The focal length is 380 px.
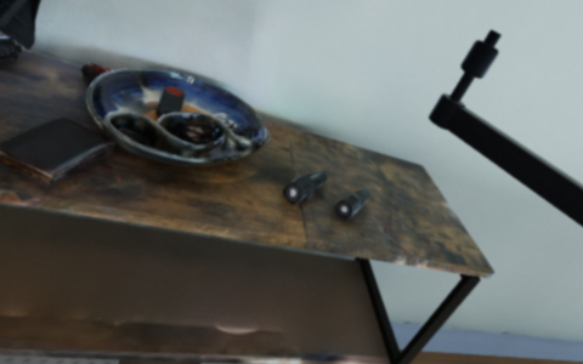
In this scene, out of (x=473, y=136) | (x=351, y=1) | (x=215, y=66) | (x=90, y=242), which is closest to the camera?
(x=473, y=136)

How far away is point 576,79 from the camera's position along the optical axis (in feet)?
2.783

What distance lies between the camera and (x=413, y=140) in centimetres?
91.5

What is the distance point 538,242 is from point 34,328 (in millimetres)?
1342

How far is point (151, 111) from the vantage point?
68.2 cm

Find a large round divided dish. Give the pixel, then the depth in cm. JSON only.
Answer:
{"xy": [203, 98], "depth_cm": 76.2}

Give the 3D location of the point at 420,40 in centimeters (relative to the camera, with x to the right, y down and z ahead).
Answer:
(28.0, -30.6, 76.0)

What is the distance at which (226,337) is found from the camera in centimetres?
80.6

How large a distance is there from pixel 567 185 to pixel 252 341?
0.687 meters

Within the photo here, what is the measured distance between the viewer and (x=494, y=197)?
1.064 meters

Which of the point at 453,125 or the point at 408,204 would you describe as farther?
the point at 408,204

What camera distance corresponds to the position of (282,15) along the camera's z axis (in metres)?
0.709

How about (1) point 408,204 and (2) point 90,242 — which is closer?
(1) point 408,204

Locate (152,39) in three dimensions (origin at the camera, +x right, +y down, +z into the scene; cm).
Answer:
(-25.2, -26.8, 72.0)

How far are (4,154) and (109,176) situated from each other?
111 millimetres

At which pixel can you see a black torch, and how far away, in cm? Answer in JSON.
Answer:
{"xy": [315, 180], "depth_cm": 65.5}

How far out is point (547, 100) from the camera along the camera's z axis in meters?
0.878

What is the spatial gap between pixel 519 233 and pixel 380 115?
695 millimetres

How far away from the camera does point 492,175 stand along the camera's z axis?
1.012 m
